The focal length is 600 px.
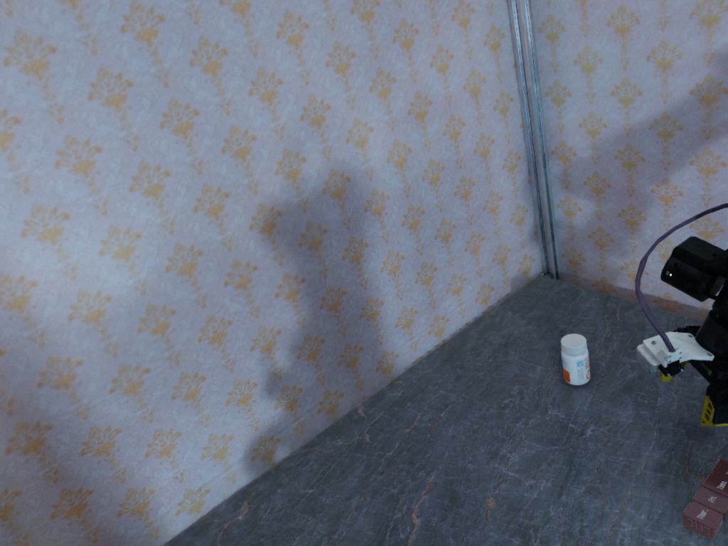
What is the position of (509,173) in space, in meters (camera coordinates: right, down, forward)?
(0.308, -0.211, 1.265)

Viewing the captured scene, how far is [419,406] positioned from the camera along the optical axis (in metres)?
1.089

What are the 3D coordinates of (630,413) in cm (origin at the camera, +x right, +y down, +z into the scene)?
(42.4, 22.4, 95.2)

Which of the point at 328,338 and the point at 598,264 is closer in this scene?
the point at 328,338

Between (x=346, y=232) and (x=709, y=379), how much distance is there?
0.587 meters

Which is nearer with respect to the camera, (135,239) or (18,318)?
(18,318)

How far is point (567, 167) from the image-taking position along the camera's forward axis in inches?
49.52

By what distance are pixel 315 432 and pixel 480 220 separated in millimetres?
543

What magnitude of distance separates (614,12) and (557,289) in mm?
561

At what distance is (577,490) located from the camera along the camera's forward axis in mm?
852

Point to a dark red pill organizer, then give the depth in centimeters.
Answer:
(705, 512), 75.0 centimeters

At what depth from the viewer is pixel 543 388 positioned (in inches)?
41.36

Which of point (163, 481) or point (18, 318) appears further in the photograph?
point (163, 481)

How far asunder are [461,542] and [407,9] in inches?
33.11

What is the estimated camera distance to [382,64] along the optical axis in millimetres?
1007

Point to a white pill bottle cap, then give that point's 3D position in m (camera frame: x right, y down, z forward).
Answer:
(575,342), at (0.357, 0.117, 1.009)

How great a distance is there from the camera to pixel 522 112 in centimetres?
124.7

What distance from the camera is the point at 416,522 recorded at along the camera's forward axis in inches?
34.26

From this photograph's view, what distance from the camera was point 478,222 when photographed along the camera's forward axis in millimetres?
1241
